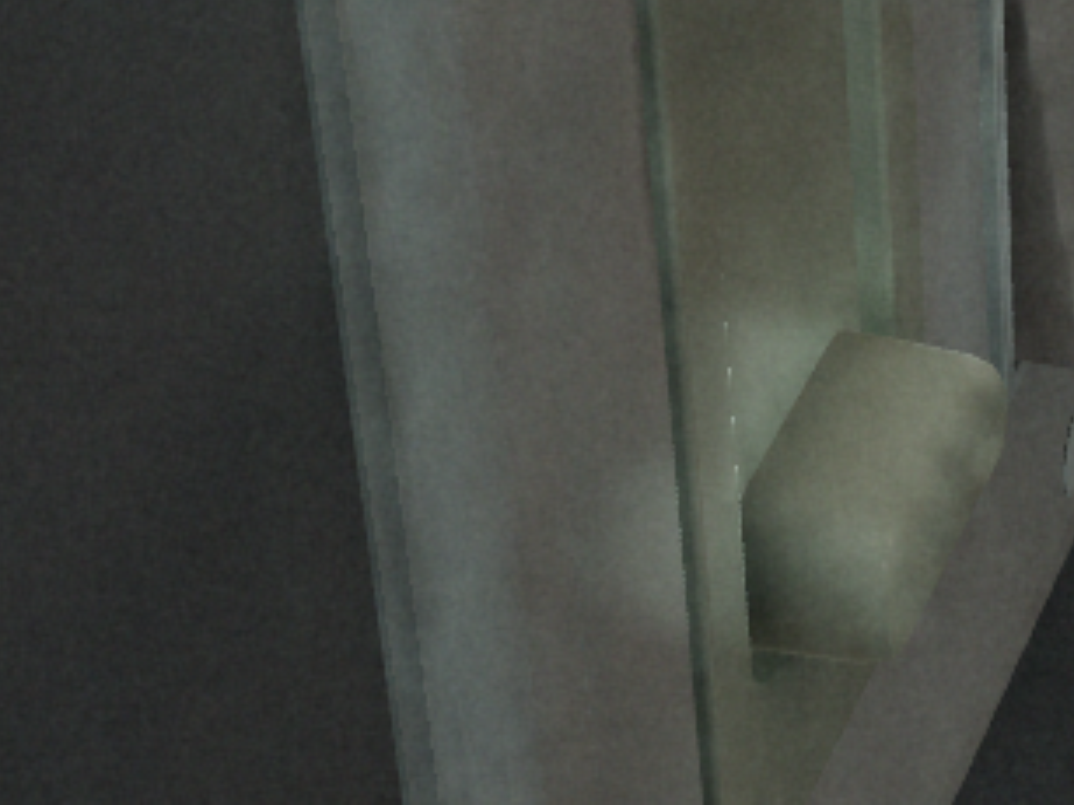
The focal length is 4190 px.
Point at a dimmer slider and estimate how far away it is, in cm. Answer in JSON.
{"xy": [869, 502], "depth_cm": 20.9}
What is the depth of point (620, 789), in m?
0.195
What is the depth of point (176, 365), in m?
0.157
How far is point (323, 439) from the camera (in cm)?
17.1
